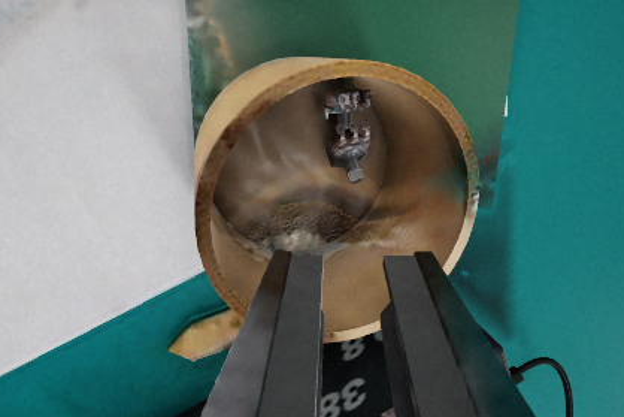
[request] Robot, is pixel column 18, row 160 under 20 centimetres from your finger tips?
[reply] Yes
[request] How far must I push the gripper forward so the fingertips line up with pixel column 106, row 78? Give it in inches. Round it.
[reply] I'd say 3 inches.
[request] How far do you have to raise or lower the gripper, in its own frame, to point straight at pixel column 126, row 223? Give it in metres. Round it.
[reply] Move the gripper 0.01 metres down.
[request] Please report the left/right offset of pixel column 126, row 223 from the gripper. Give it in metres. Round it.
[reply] Just about 0.09 metres to the left.
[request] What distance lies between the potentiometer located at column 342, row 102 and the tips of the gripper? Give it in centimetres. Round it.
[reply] About 7 centimetres.
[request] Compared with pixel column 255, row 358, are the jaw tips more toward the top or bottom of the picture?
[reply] The jaw tips are closer to the top edge than pixel column 255, row 358.
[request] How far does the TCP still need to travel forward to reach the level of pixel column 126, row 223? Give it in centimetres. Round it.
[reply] 7 centimetres.
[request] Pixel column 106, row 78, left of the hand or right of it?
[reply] Should be left.
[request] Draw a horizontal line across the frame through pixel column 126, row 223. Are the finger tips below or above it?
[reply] In the frame, the finger tips are below pixel column 126, row 223.
